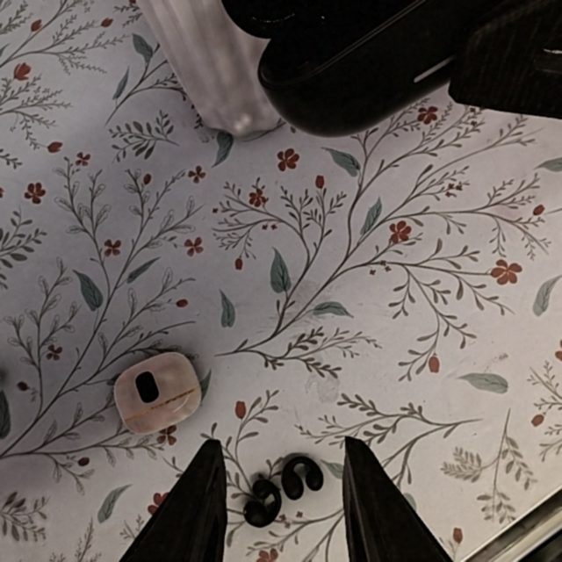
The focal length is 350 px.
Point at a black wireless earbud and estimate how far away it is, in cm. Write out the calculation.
Position in the image: (292, 480)
Endpoints: (281, 484), (319, 468)
Size in the image = √((319 − 281)² + (484 − 468)²) = 41 px
True size ≈ 2.6 cm
Distance from the camera = focal length × true size / size in the image = 350 × 2.6 / 41 = 22.2 cm
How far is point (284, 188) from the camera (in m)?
0.251
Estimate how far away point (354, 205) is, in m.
0.245
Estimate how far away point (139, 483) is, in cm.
23.7
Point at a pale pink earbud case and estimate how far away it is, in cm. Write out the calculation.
Position in the image: (145, 393)
Endpoints: (118, 409), (196, 376)
Size in the image = √((196 − 118)² + (409 − 376)²) = 85 px
True size ≈ 5.3 cm
Distance from the camera = focal length × true size / size in the image = 350 × 5.3 / 85 = 21.8 cm
